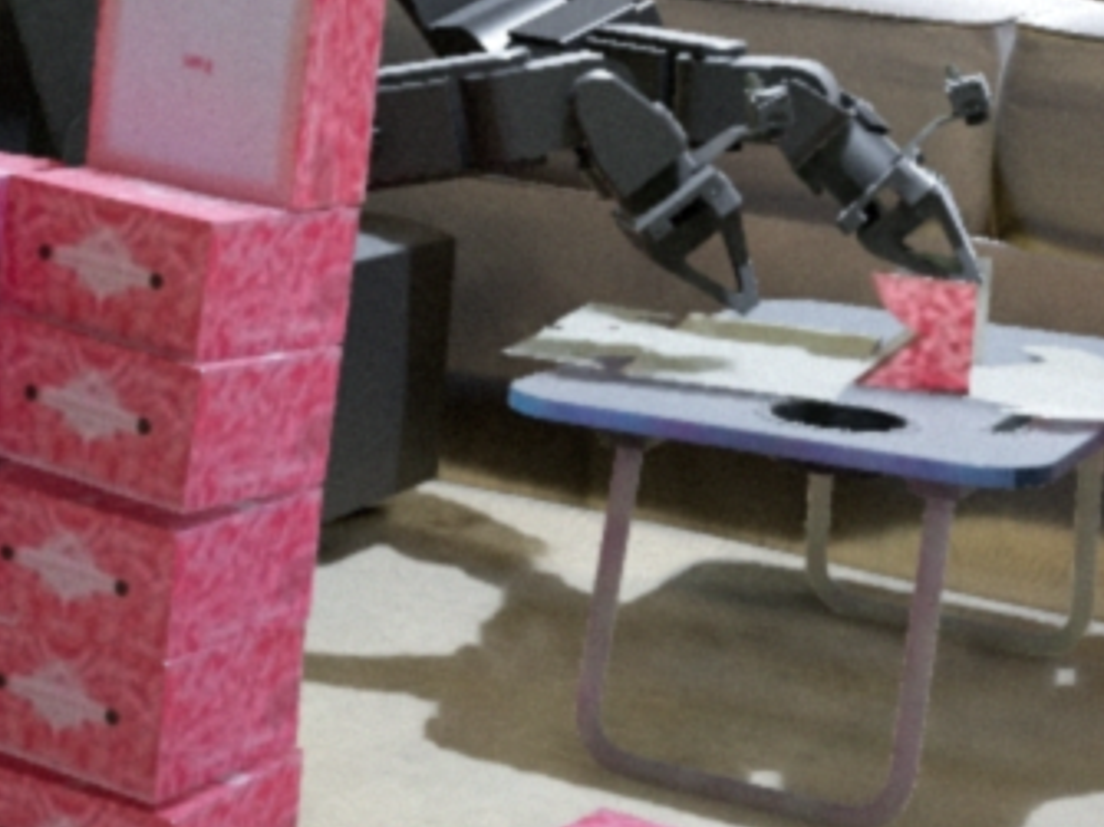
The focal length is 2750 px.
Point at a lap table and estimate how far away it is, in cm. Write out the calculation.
Position in the image: (1033, 456)
Edges: (775, 816), (826, 399)
Size in the image = sqrt((826 - 775)^2 + (816 - 399)^2) = 420 px
Actual size: about 26.6 cm
Distance from the camera = focal length * actual size / size in the image = 2750 * 26.6 / 420 = 174.2 cm
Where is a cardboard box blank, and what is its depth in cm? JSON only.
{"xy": [944, 317], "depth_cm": 180.7}
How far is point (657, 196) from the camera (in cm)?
181.4
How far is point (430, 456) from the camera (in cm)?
233.0
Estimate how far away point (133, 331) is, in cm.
145.7
